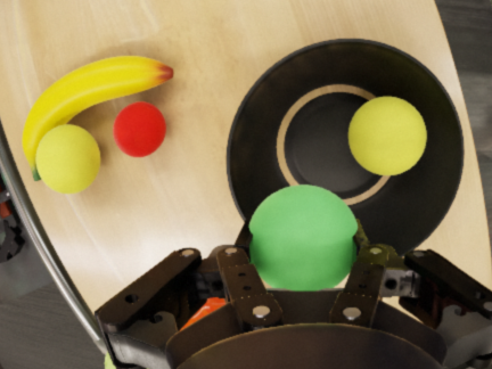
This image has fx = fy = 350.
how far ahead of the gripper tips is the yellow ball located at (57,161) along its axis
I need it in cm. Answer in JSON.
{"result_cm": 4.2}

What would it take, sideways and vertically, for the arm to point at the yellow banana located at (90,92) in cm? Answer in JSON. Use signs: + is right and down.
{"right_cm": -17.2, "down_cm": -8.3}

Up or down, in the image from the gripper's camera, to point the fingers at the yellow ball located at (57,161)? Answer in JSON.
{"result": "up"}

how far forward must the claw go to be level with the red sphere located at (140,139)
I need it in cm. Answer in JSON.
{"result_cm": 5.8}

